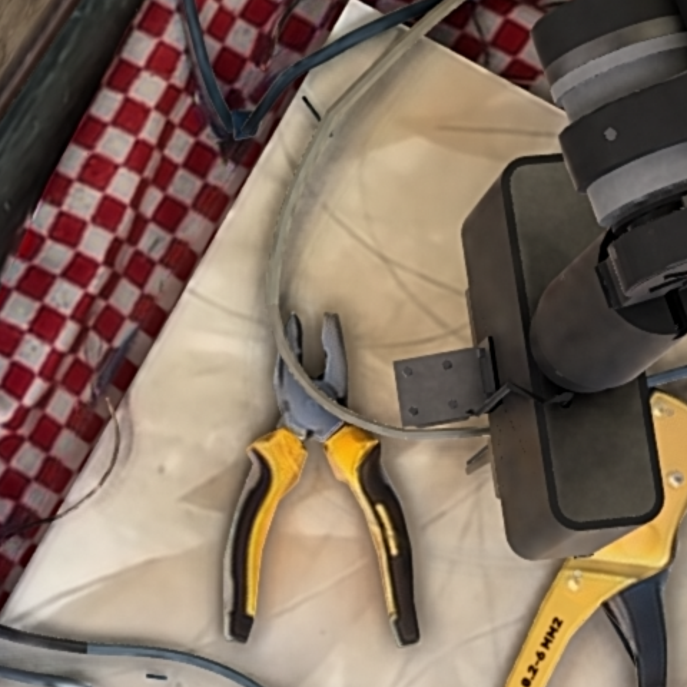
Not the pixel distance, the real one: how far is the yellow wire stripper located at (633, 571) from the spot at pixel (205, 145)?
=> 28 cm
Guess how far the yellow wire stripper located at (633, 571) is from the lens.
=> 167 cm
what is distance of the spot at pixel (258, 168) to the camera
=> 172 cm
